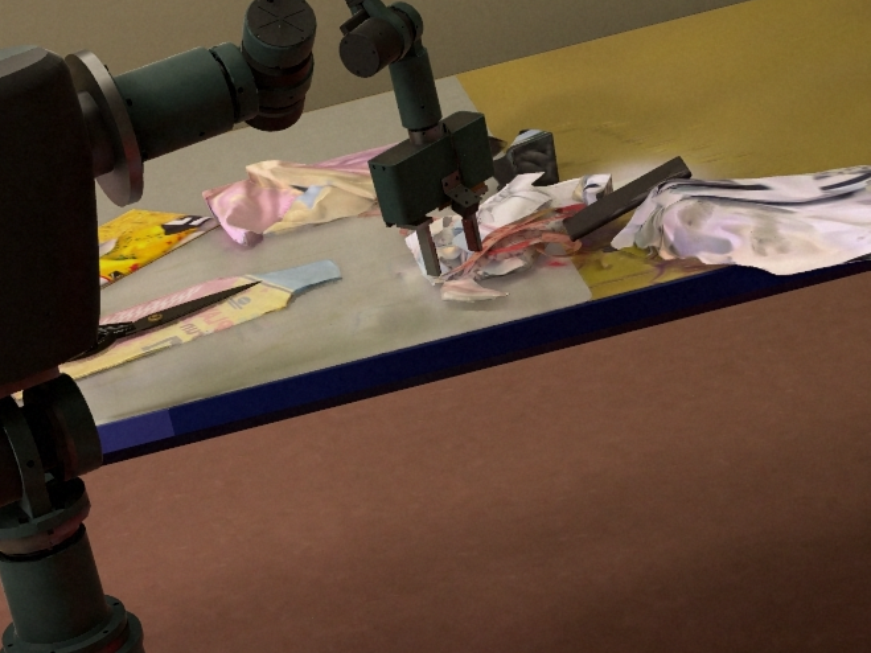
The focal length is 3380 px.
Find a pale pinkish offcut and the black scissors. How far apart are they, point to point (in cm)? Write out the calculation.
Pale pinkish offcut: at (465, 286), depth ≈ 388.8 cm
Black scissors: at (103, 341), depth ≈ 396.9 cm
Offset in the image plane ≈ 42.7 cm
Depth offset = 396.9 - 388.8 = 8.1 cm
Total distance = √(offset in the image plane² + depth offset²) = √(42.7² + 8.1²) = 43.5 cm
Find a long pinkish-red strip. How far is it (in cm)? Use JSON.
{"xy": [539, 247], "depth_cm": 394.0}
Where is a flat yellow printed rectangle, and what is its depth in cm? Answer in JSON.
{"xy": [153, 233], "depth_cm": 428.8}
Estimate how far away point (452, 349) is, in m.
3.799
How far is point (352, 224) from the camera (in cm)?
419.3
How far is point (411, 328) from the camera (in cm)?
384.5
